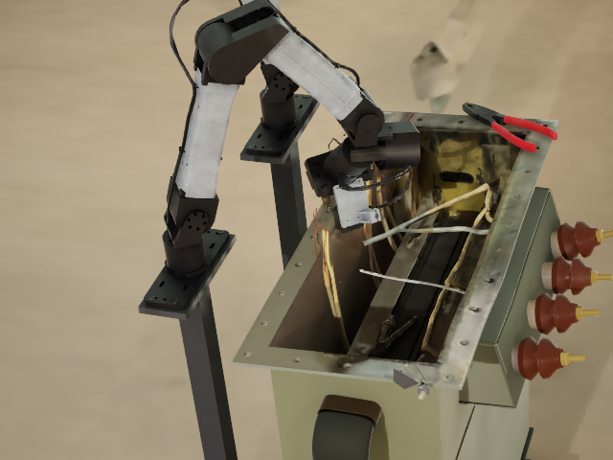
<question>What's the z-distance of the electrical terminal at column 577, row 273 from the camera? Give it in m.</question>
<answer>2.3 meters</answer>
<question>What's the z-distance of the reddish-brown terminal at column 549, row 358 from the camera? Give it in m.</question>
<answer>2.1 meters</answer>
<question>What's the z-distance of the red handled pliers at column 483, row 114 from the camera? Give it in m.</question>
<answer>2.5 meters</answer>
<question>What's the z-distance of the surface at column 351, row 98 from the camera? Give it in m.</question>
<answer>2.1 meters</answer>
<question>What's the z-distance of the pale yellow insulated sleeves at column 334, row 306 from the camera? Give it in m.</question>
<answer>2.3 meters</answer>
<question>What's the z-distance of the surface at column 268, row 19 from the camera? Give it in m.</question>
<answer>2.0 meters</answer>
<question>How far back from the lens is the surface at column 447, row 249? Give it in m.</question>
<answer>2.5 meters</answer>
